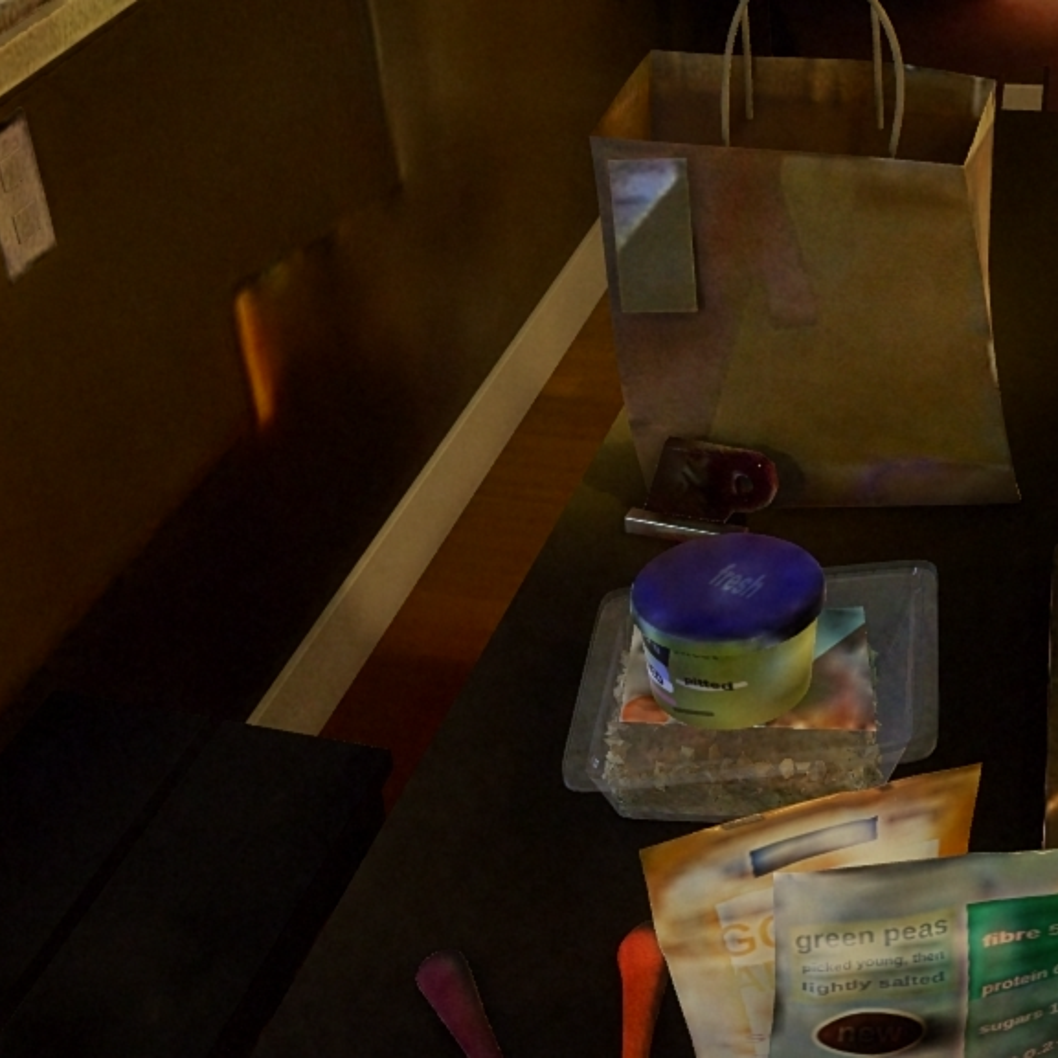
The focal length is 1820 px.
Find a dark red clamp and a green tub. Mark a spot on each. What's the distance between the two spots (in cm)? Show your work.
Dark red clamp: at (687, 482), depth ≈ 114.3 cm
Green tub: at (754, 603), depth ≈ 89.7 cm
Difference in the image plane ≈ 6.6 cm
Depth difference = 114.3 − 89.7 = 24.6 cm
Distance = √(difference in the image plane² + depth difference²) = √(6.6² + 24.6²) = 25.5 cm
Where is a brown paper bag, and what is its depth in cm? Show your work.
Location: (845, 324)
Opposite edges: (789, 57), (816, 506)
Apparent size = √((816 − 789)² + (506 − 57)²) = 450 px
Actual size ≈ 28.0 cm
Depth = focal length × actual size ÷ apparent size = 1820 × 28.0 ÷ 450 = 113.2 cm
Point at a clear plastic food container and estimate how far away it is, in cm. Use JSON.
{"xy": [897, 693], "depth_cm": 92.6}
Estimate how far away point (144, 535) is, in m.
1.790
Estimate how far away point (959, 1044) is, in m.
0.682
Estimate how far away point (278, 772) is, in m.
1.477
